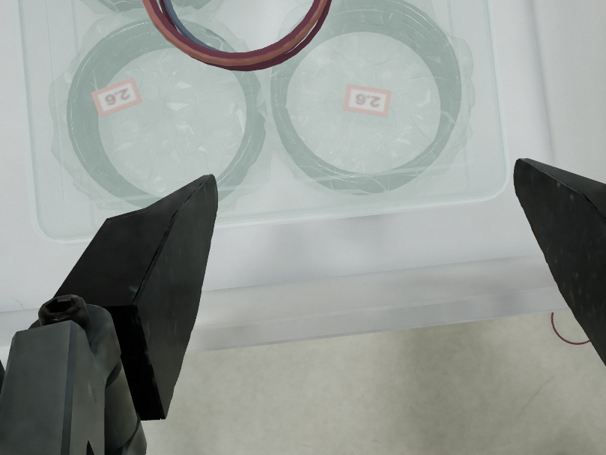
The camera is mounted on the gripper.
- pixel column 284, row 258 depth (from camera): 8.4 in
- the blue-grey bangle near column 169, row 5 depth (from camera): 7.1 in
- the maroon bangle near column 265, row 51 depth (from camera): 6.7 in
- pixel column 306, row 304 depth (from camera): 7.0 in
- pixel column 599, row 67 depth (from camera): 7.1 in
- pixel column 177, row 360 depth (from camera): 3.8 in
